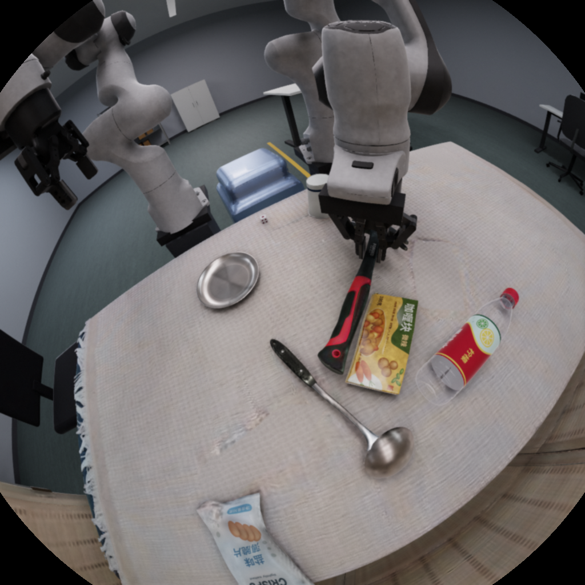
1. Distance from the clear plastic bottle seen at column 460, row 356 to the round steel dish seen at column 229, row 268?
~44.3 cm.
2. Tell me the distance between the steel ladle seen at column 397, row 445 and the light blue snack bag seen at column 245, row 545.
~24.4 cm.
3. Estimate how far from the lens the round steel dish seen at column 229, row 268 is.
~50.0 cm.
4. In this picture, how far from the camera is the point at column 171, row 406?
~35.5 cm.
5. For the steel ladle seen at column 397, row 445 and the point at column 324, row 225, which is farther from the camera?
The point at column 324, row 225.
6. Which is further off, the point at column 344, row 164 or the point at column 508, row 356?
The point at column 508, row 356.
